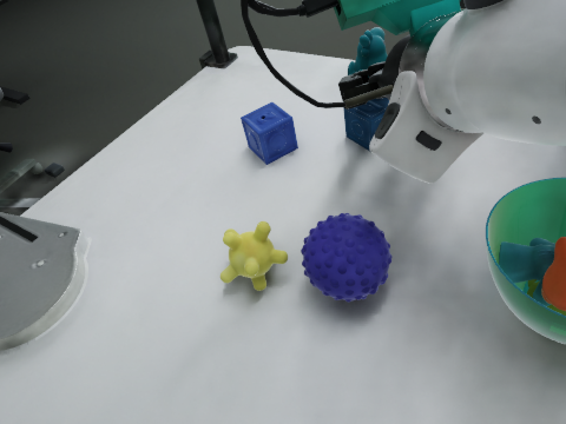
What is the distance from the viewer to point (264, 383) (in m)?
0.390

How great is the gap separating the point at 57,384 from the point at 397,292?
1.137ft

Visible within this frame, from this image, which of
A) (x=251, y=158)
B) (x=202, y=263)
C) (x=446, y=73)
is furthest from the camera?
(x=251, y=158)

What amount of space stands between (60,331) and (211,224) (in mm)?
202

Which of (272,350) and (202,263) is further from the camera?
(202,263)

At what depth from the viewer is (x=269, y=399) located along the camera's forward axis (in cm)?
37.9

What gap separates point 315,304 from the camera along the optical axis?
1.433 ft

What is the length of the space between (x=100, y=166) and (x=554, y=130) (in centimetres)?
61.7

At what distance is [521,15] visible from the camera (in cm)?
21.9

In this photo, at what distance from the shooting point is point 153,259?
517mm

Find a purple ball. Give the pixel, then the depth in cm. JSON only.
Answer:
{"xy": [353, 260], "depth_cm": 37.5}

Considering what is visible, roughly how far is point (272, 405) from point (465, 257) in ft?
0.785

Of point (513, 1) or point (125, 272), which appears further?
point (125, 272)

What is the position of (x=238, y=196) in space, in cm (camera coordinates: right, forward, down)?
(-5.8, 56.8, -2.1)

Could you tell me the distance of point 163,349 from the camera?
432 mm

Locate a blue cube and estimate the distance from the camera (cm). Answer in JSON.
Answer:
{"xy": [275, 123], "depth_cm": 57.6}

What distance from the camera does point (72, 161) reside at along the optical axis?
2.049m

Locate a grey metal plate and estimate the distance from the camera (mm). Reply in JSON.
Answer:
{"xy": [7, 298], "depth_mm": 488}

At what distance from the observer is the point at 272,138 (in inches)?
22.80

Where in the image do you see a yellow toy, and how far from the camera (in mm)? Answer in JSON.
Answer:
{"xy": [262, 252], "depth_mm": 434}

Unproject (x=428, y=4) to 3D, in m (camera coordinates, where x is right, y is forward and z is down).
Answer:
(0.112, 0.336, -0.161)
